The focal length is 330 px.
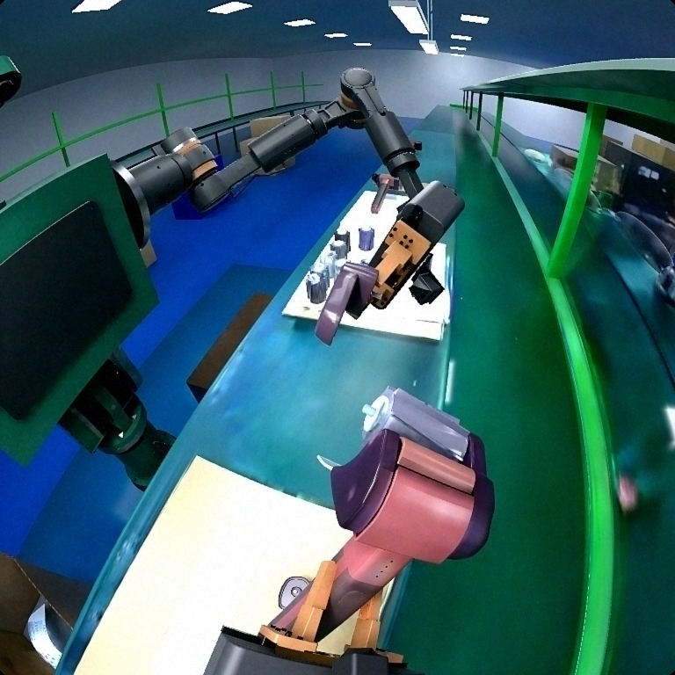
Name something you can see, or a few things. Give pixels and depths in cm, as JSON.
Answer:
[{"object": "cardboard", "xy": [364, 322], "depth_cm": 76.2}]

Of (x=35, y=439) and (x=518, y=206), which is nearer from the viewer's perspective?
(x=35, y=439)

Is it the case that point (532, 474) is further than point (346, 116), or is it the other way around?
point (346, 116)

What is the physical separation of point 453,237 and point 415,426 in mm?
1037

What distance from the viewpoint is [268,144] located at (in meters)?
0.527

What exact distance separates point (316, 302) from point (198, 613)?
70.0 centimetres

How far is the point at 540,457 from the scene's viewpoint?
500 millimetres

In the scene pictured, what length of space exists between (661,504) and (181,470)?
96.8 cm

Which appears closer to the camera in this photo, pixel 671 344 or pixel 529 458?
pixel 529 458

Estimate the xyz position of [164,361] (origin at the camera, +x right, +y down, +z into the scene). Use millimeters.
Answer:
(-1012, 142, 1730)

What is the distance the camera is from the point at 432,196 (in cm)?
29.9

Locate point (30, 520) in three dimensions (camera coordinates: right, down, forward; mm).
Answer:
(-1565, 934, 941)

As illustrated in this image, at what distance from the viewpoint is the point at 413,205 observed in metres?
0.279

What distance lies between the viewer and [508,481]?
0.478 meters

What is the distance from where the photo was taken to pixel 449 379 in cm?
65.0

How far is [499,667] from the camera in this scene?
0.825 feet

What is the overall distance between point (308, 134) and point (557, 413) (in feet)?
2.458

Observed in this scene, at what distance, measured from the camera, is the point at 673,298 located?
76.7 cm
